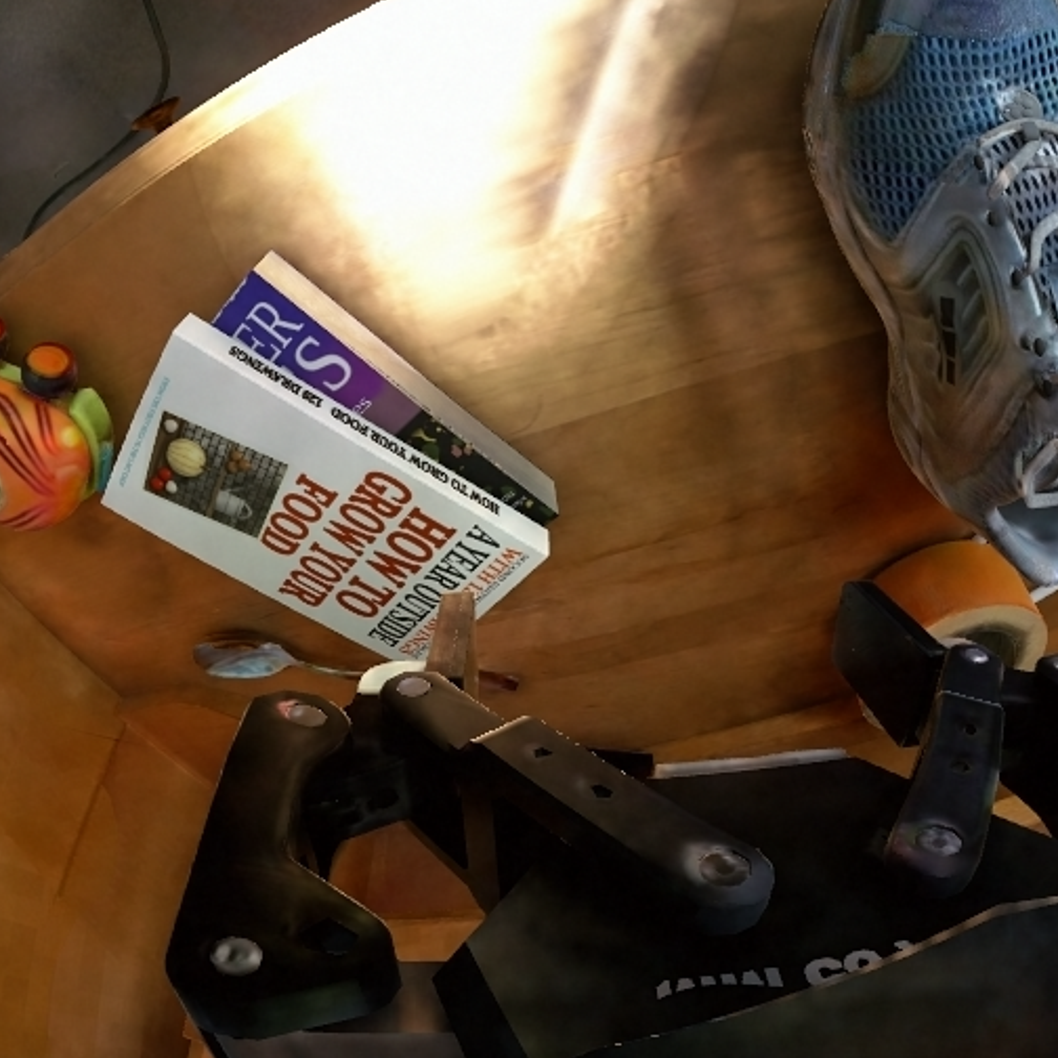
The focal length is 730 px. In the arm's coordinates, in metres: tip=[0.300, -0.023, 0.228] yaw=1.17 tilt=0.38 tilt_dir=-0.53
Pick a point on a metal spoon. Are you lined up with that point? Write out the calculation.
Metal spoon: at (246, 664)
Where the gripper would land: (615, 322)
Gap right in the image ≈ -0.216 m
Gap up in the image ≈ -0.231 m
Image right, in the arm's axes = (cos(yaw), sin(yaw)) = (cos(1.17), sin(1.17)) = (0.390, 0.921)
Image up, in the arm's axes = (-sin(yaw), cos(yaw)) = (-0.921, 0.390)
Move = gap right × image right + gap up × image up = -0.216 × (0.390, 0.921) + (-0.231) × (-0.921, 0.390) = (0.129, -0.289) m
New position = tip + move = (0.300, -0.023) + (0.129, -0.289) = (0.429, -0.312) m
Distance to move = √(0.129² + (-0.289)²) = 0.316 m
Lined up (within 0.02 m)? 0.316 ≥ 0.02, so no
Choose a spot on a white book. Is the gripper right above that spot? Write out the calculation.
White book: at (332, 553)
Where the gripper would land: (615, 322)
Gap right in the image ≈ -0.119 m
Gap up in the image ≈ -0.086 m
Image right, in the arm's axes = (cos(yaw), sin(yaw)) = (cos(1.17), sin(1.17)) = (0.390, 0.921)
Image up, in the arm's axes = (-sin(yaw), cos(yaw)) = (-0.921, 0.390)
Move = gap right × image right + gap up × image up = -0.119 × (0.390, 0.921) + (-0.086) × (-0.921, 0.390) = (0.033, -0.143) m
New position = tip + move = (0.300, -0.023) + (0.033, -0.143) = (0.333, -0.166) m
Distance to move = √(0.033² + (-0.143)²) = 0.147 m
Lined up (within 0.02 m)? 0.147 ≥ 0.02, so no
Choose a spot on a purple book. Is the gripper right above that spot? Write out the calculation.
Purple book: at (332, 351)
Where the gripper would land: (615, 322)
Gap right in the image ≈ -0.108 m
Gap up in the image ≈ 0.002 m
Image right, in the arm's axes = (cos(yaw), sin(yaw)) = (cos(1.17), sin(1.17)) = (0.390, 0.921)
Image up, in the arm's axes = (-sin(yaw), cos(yaw)) = (-0.921, 0.390)
Move = gap right × image right + gap up × image up = -0.108 × (0.390, 0.921) + 0.002 × (-0.921, 0.390) = (-0.044, -0.099) m
New position = tip + move = (0.300, -0.023) + (-0.044, -0.099) = (0.256, -0.122) m
Distance to move = √((-0.044)² + (-0.099)²) = 0.108 m
Lined up (within 0.02 m)? 0.108 ≥ 0.02, so no
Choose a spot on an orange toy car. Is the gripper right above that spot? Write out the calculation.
Orange toy car: at (19, 431)
Where the gripper would land: (615, 322)
Gap right in the image ≈ -0.258 m
Gap up in the image ≈ -0.018 m
Image right, in the arm's axes = (cos(yaw), sin(yaw)) = (cos(1.17), sin(1.17)) = (0.390, 0.921)
Image up, in the arm's axes = (-sin(yaw), cos(yaw)) = (-0.921, 0.390)
Move = gap right × image right + gap up × image up = -0.258 × (0.390, 0.921) + (-0.018) × (-0.921, 0.390) = (-0.084, -0.245) m
New position = tip + move = (0.300, -0.023) + (-0.084, -0.245) = (0.216, -0.268) m
Distance to move = √((-0.084)² + (-0.245)²) = 0.259 m
Lined up (within 0.02 m)? 0.259 ≥ 0.02, so no
